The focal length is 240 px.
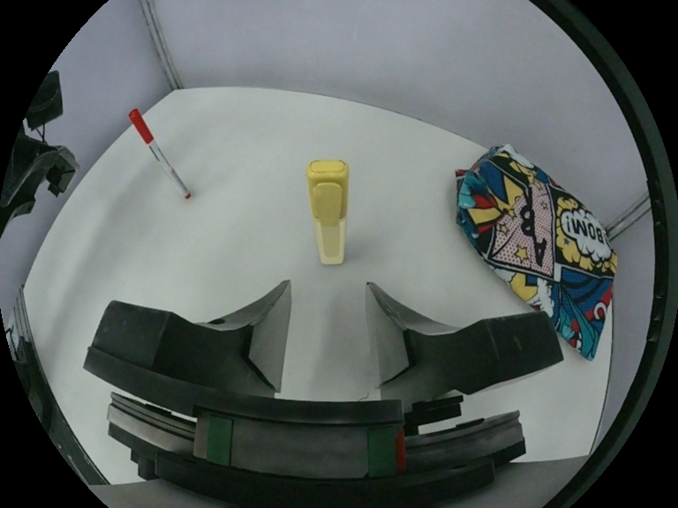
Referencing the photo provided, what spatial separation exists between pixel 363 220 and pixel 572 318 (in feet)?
0.91

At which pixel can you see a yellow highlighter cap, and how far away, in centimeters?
(334, 175), 11.7 centimeters

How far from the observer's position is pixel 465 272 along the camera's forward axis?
22.0cm

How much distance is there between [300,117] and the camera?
333mm

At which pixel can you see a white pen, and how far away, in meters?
(166, 165), 0.205 meters

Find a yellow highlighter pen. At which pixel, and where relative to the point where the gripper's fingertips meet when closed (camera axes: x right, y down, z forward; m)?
[324,235], offset (-0.004, -0.030, 0.028)

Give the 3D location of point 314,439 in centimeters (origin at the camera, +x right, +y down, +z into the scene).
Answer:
(-0.3, 2.4, 2.4)

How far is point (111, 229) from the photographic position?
0.24 m

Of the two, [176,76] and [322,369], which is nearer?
[322,369]

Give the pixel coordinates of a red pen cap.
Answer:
(134,115)

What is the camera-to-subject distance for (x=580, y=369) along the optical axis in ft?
0.52

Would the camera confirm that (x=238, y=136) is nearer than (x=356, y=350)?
No

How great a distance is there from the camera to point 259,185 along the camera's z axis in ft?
0.88

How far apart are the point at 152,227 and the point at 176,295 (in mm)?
114

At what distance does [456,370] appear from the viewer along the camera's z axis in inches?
1.66

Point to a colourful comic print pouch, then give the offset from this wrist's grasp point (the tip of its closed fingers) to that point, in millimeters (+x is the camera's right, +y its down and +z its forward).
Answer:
[531, 221], offset (230, -53, 65)

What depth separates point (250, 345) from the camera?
0.227 ft

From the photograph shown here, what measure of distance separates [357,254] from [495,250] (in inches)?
5.62

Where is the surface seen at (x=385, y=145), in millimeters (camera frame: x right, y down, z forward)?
(64, -150, 301)

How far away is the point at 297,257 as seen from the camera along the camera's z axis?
0.23 m

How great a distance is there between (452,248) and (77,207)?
690mm

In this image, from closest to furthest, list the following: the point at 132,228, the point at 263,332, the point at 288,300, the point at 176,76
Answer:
the point at 263,332 → the point at 288,300 → the point at 132,228 → the point at 176,76
